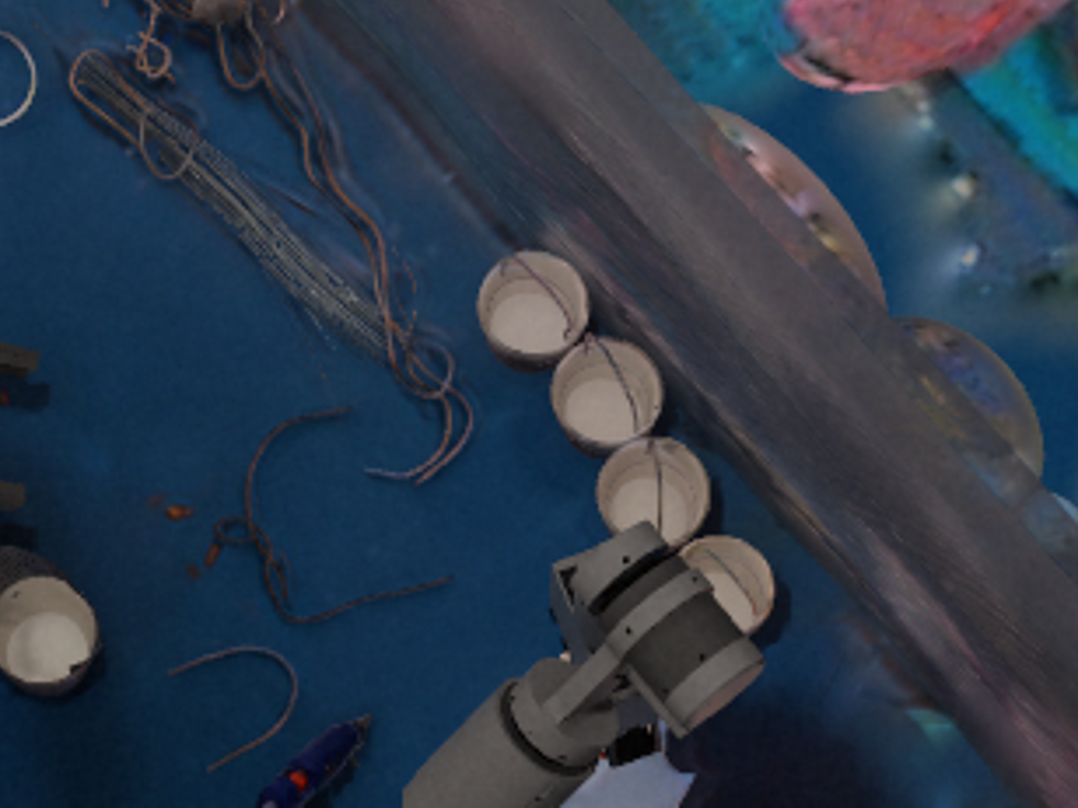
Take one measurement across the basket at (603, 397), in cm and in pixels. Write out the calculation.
Real size ~ 7.7 cm
Opposite edges: (567, 435), (647, 355)
Size in pixels = sqrt((647 - 567)**2 + (435 - 355)**2) = 113 px
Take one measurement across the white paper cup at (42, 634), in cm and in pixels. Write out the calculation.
Real size ~ 7.8 cm
Opposite edges: (2, 594), (83, 676)
Size in pixels = sqrt((83 - 2)**2 + (676 - 594)**2) = 115 px
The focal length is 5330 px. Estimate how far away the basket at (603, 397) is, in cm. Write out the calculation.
Depth = focal length * real size / size in pixels = 5330 * 7.7 / 113 = 363.2 cm
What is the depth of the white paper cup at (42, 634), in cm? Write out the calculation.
Depth = focal length * real size / size in pixels = 5330 * 7.8 / 115 = 361.5 cm
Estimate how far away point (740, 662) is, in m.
2.901
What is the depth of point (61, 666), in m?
3.538
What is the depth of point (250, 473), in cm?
357.9
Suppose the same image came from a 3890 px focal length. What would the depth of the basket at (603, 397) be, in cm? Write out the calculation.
Depth = focal length * real size / size in pixels = 3890 * 7.7 / 113 = 265.1 cm
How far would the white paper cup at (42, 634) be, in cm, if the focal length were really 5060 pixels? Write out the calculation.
Depth = focal length * real size / size in pixels = 5060 * 7.8 / 115 = 343.2 cm
